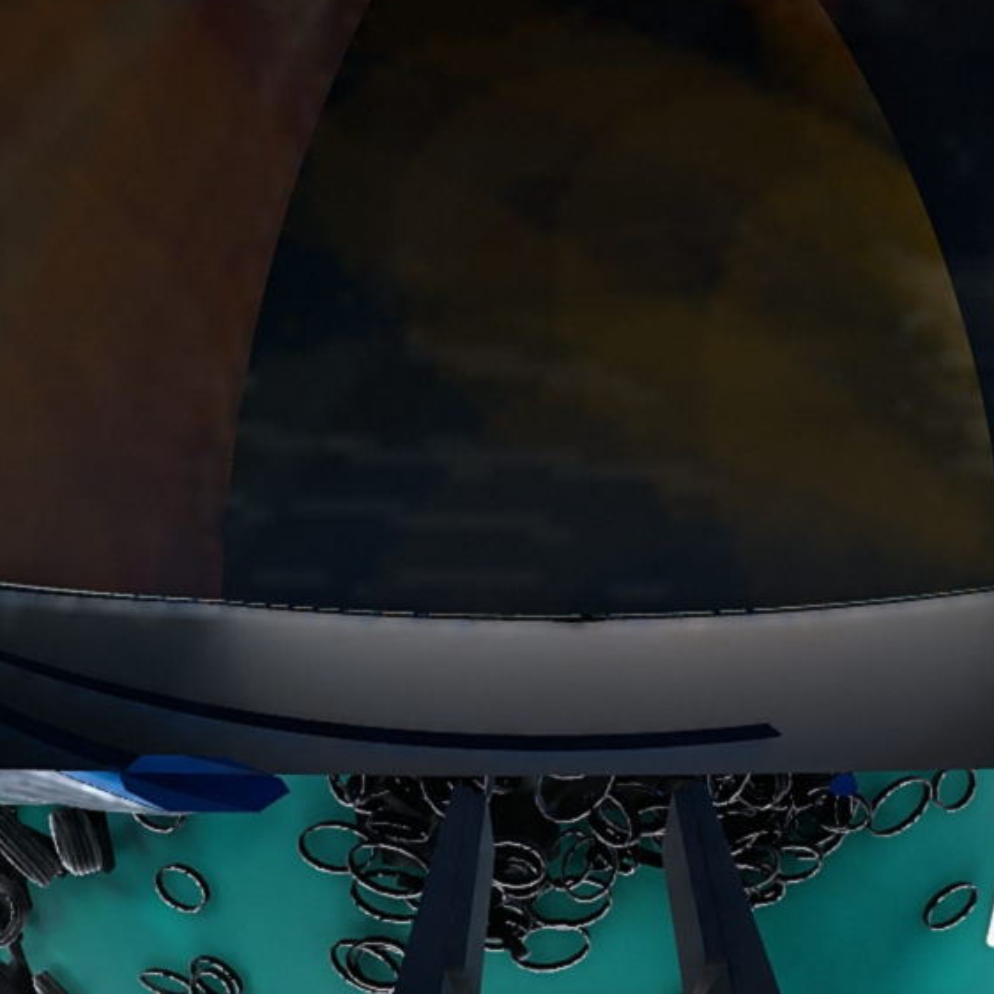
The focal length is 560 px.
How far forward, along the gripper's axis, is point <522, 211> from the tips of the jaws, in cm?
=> 10.6cm
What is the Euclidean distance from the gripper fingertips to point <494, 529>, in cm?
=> 7.5cm
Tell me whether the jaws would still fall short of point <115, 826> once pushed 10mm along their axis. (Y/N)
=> Y
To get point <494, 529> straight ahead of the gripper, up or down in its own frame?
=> up
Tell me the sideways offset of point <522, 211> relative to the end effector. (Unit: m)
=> left by 0.016m
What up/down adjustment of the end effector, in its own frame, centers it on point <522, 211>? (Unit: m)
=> up by 0.135m
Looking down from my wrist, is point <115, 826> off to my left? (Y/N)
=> Y
